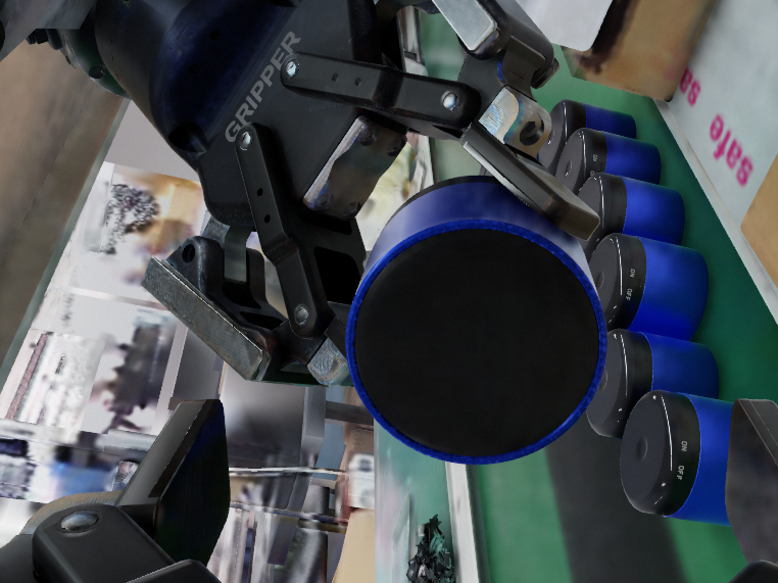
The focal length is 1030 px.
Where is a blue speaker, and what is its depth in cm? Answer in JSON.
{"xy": [440, 321], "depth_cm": 23.0}
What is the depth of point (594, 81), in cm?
63.8
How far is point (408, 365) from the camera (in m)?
0.233
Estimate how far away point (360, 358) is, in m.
0.233
